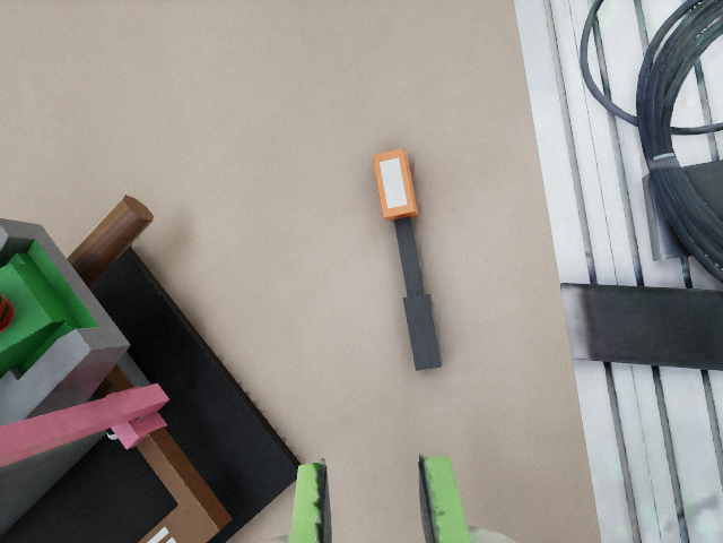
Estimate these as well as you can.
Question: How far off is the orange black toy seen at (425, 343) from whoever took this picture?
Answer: About 238 mm.

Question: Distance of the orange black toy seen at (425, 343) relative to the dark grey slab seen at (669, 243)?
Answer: About 212 mm.

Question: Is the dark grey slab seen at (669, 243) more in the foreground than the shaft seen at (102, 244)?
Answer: No.

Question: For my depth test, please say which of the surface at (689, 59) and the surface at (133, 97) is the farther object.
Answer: The surface at (689, 59).

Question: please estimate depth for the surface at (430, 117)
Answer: About 255 mm.

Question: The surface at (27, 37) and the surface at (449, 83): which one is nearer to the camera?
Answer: The surface at (449, 83).

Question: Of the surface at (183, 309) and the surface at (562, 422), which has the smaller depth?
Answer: The surface at (562, 422).

